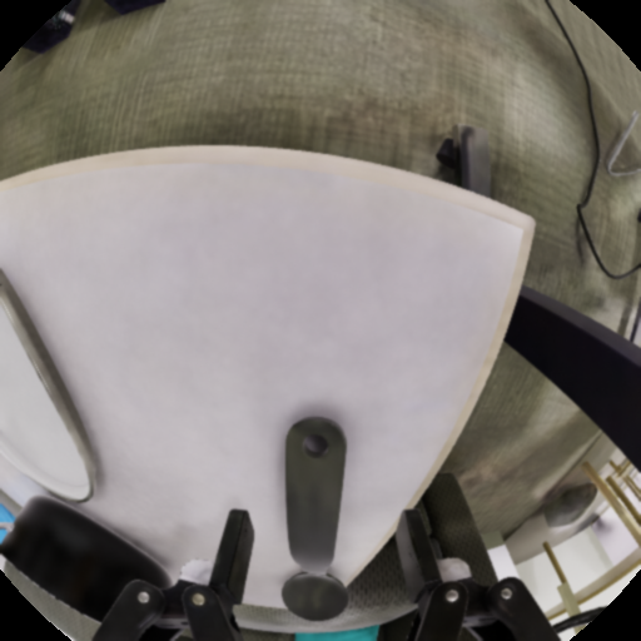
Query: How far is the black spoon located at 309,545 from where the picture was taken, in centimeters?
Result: 11 centimeters.
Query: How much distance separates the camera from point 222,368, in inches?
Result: 4 inches.
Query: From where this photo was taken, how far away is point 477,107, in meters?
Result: 0.40 meters.
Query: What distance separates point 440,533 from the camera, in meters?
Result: 0.49 meters.
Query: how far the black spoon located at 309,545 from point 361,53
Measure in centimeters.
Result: 70 centimeters.
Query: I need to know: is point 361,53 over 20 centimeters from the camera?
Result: Yes.
